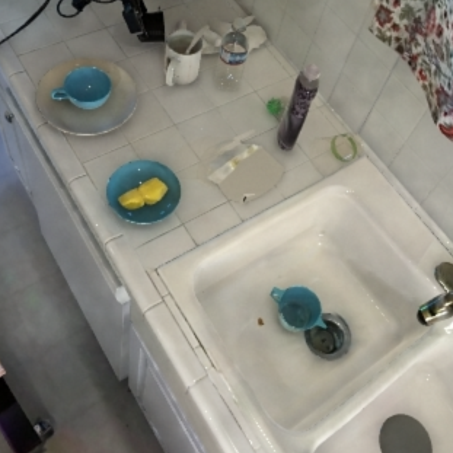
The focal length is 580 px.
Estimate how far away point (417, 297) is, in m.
1.241
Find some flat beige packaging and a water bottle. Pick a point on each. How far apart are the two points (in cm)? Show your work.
Flat beige packaging: pixel (245, 176), depth ≈ 126.2 cm
Water bottle: pixel (229, 82), depth ≈ 135.7 cm
Offset in the image plane ≈ 22.0 cm
Depth offset = 135.7 - 126.2 = 9.5 cm
Total distance = √(offset in the image plane² + depth offset²) = √(22.0² + 9.5²) = 24.0 cm
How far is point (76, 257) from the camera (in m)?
1.545
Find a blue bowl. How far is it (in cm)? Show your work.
Location: (118, 184)
Edges: (106, 192), (180, 192)
Size in the image = 180 - 106 = 74 px
Real size ≈ 14.4 cm
Distance from the camera = focal length × real size / size in the image = 580 × 14.4 / 74 = 112.9 cm
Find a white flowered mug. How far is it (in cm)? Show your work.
Location: (176, 73)
Edges: (183, 29), (183, 84)
Size in the image = 84 - 29 = 55 px
Real size ≈ 12.6 cm
Distance from the camera = focal length × real size / size in the image = 580 × 12.6 / 55 = 132.9 cm
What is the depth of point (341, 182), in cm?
129.8
